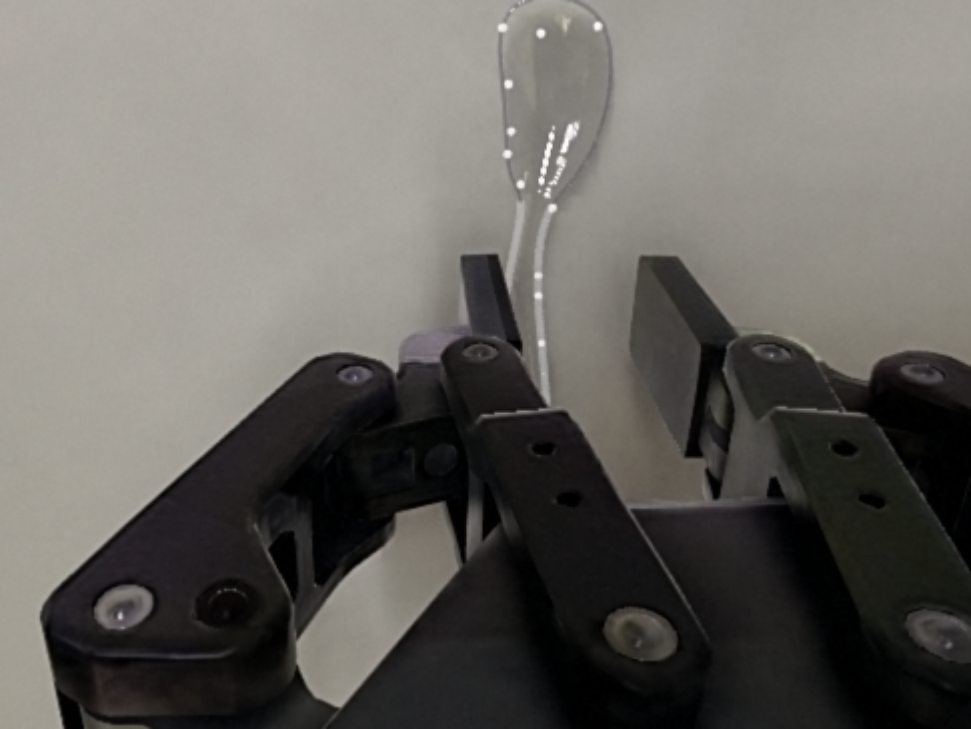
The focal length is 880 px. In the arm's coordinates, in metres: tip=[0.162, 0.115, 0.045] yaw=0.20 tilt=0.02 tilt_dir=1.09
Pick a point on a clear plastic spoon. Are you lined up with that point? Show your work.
Clear plastic spoon: at (541, 143)
Where the gripper would land: (543, 261)
Error right in the picture ≈ -0.003 m
Error up in the picture ≈ 0.027 m
Picture right, in the arm's axes = (cos(yaw), sin(yaw)) = (cos(0.20), sin(0.20)) = (0.980, 0.199)
Picture up, in the arm's axes = (-sin(yaw), cos(yaw)) = (-0.199, 0.980)
Move = error right × picture right + error up × picture up = -0.003 × (0.980, 0.199) + 0.027 × (-0.199, 0.980) = (-0.008, 0.026) m
Goal = tip + move = (0.162, 0.115) + (-0.008, 0.026) = (0.154, 0.141) m
Distance to move = √((-0.008)² + 0.026²) = 0.027 m
Lined up (within 0.02 m)? 0.027 ≥ 0.02, so no
